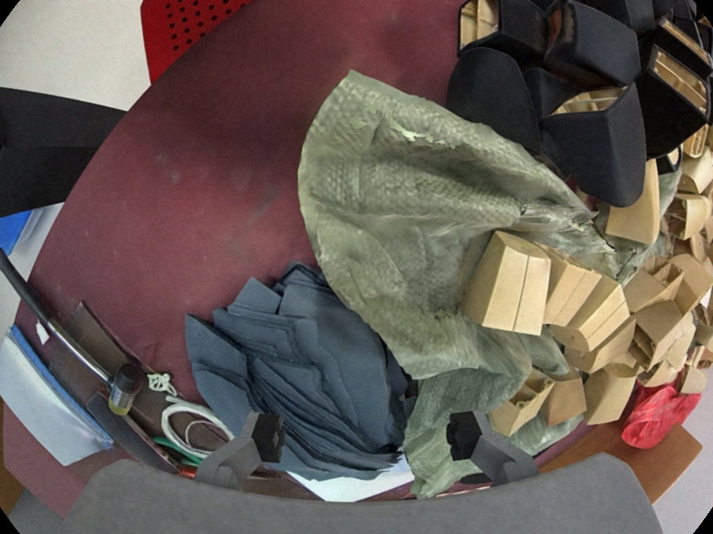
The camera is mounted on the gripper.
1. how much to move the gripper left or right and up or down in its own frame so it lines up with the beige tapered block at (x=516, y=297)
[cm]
The in-plane displacement from the gripper axis to the beige tapered block at (x=516, y=297) amounts to 11.2 cm to the right and 2.4 cm up.
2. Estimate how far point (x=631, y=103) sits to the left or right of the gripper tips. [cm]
The left/right gap between the gripper fingers and point (x=631, y=103) measures 16.7 cm to the right.
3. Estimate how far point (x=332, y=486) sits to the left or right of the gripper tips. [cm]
The left/right gap between the gripper fingers and point (x=332, y=486) measures 3.7 cm to the left.
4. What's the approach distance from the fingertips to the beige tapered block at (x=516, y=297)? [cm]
Along where the gripper points, the separation between its tips and the beige tapered block at (x=516, y=297) is 8.4 cm.
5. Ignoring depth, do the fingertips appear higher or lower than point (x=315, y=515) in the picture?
The fingertips are higher in the picture.
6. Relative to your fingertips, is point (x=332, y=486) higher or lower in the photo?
Point (x=332, y=486) is lower in the photo.
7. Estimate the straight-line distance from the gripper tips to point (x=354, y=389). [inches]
From the end effector fingertips to point (x=354, y=389) it is 4.3 in.
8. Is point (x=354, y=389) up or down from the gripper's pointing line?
To aim directly at point (x=354, y=389), the end effector must shift, in its own frame, down.
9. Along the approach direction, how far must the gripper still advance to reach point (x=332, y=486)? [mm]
Counting only the direction the gripper points, point (x=332, y=486) is ahead of the jaw tips by 115 mm.
